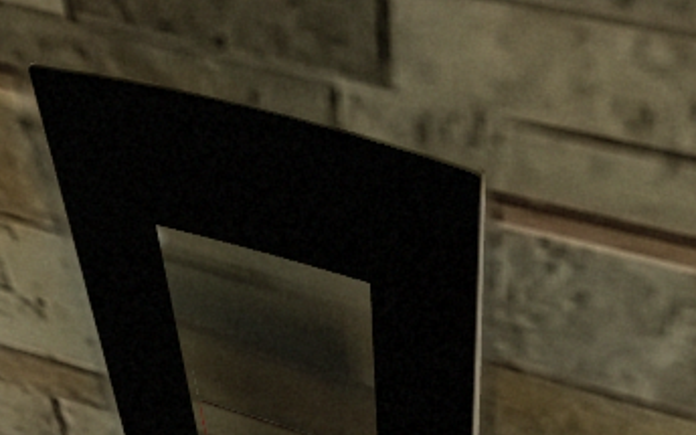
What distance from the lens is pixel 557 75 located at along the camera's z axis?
0.498 ft

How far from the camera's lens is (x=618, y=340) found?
17.7 centimetres

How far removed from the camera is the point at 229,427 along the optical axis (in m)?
0.243

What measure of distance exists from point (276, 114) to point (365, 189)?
0.018m

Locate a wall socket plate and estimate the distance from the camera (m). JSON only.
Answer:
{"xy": [116, 144], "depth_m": 0.199}

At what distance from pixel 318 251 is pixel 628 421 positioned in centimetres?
6.1

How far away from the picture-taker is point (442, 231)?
0.176 m

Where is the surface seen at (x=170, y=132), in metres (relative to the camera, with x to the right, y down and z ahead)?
(-0.029, -0.014, 0.192)

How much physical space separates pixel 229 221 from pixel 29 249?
0.056 metres

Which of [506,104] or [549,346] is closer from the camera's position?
[506,104]

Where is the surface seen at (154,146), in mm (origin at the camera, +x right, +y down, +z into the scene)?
(-33, -12, 195)

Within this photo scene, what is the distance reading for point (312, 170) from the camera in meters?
0.182

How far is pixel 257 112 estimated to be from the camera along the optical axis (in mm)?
181

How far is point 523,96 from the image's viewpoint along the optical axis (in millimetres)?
156

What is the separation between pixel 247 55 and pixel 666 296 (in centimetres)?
7.5

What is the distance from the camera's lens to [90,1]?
18.4cm
